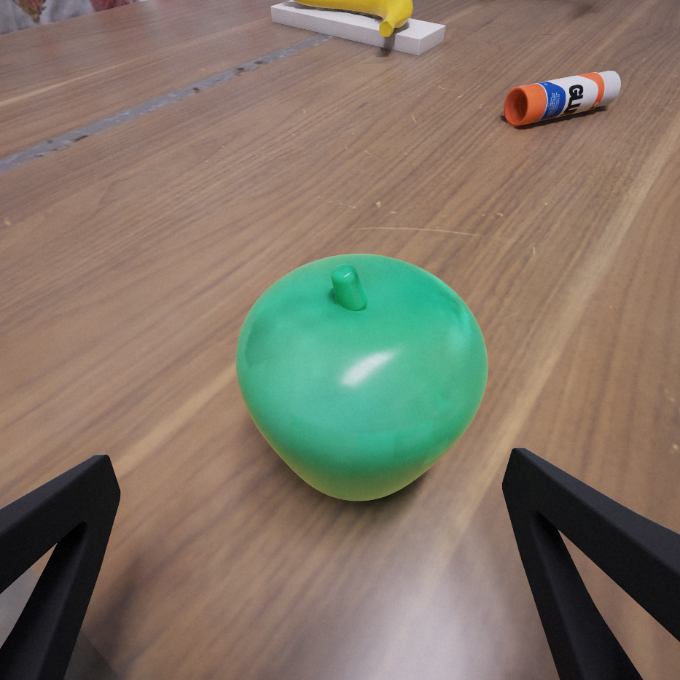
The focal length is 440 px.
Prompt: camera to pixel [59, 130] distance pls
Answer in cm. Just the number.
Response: 33.3

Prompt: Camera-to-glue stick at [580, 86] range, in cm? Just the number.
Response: 33.8

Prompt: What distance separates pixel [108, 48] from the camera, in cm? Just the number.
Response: 45.4

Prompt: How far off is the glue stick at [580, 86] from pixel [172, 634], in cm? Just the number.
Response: 42.2

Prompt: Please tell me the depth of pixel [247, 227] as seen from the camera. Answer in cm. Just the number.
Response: 25.3

